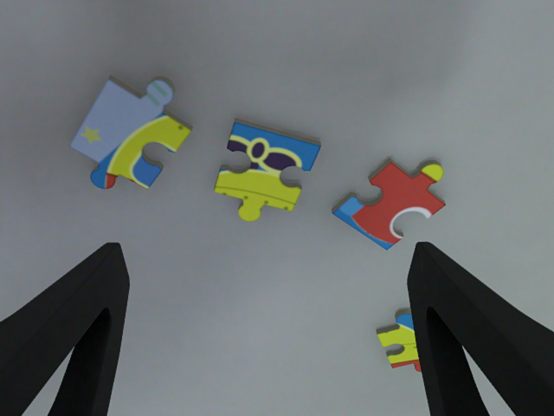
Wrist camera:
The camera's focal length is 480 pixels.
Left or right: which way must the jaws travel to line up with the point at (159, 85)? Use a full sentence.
With respect to the fingers, the point at (159, 85) is located on the left.
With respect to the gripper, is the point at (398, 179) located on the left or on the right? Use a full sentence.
To line up with the point at (398, 179), the gripper must shift right.
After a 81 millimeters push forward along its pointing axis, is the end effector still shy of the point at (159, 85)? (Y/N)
N
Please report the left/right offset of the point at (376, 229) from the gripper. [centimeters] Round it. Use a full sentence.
For the fingers to line up with the point at (376, 229), the hand should shift 4 centimeters to the right.
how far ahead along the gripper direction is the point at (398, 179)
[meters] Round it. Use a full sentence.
Along where the gripper points, the separation between its tips and the point at (398, 179) is 0.05 meters.
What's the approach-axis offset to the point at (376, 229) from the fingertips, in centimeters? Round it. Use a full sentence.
The point at (376, 229) lies ahead of the gripper tips, along the gripper axis, by 5 centimeters.
